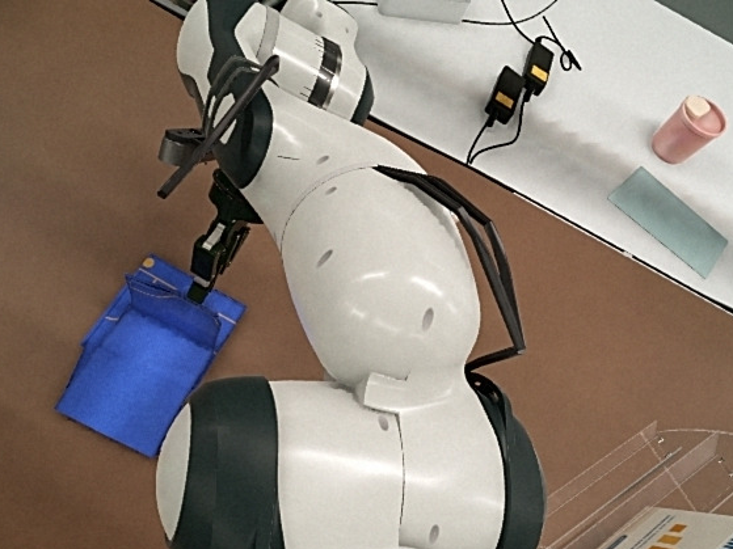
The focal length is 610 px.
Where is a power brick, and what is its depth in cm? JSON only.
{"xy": [509, 88], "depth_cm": 116.3}
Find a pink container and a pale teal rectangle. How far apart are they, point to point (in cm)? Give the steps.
Pink container: pixel (674, 147), depth ≈ 118.5 cm
Pale teal rectangle: pixel (706, 243), depth ≈ 115.6 cm
Gap across the image ≈ 19.4 cm
Depth gap = 118.5 - 115.6 = 2.9 cm
Distance = √(gap across the image² + depth gap²) = √(19.4² + 2.9²) = 19.6 cm
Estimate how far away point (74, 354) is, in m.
0.805
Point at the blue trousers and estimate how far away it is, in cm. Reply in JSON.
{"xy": [167, 343], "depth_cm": 80.9}
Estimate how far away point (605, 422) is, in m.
0.948
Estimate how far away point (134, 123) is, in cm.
97.2
